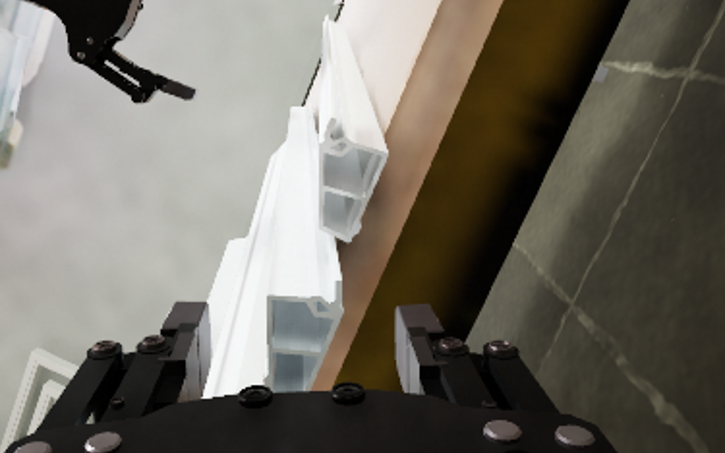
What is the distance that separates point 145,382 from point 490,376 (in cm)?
6.8

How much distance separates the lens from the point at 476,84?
228mm

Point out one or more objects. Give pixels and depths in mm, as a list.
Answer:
- profile (350, 138): 188 mm

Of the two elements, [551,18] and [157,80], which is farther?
[157,80]

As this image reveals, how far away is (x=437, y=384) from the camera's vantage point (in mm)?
140

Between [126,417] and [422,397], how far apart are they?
5.0 cm

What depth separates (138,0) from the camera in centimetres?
41.0

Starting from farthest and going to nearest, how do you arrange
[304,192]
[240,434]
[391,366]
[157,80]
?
[157,80], [304,192], [391,366], [240,434]

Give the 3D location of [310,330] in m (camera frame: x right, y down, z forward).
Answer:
(-0.014, 0.027, 0.185)

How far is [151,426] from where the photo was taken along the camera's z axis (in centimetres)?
11.0

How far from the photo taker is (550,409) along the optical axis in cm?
12.6

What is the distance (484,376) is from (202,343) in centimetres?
6.3

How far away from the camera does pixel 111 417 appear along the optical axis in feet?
0.382

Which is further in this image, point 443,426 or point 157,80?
point 157,80

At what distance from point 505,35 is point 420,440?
0.154 metres

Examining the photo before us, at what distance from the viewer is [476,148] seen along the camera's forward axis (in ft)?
0.769

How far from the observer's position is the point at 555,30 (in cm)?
22.5

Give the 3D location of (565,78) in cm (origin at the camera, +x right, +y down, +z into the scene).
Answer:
(6.6, -4.8, 23.0)
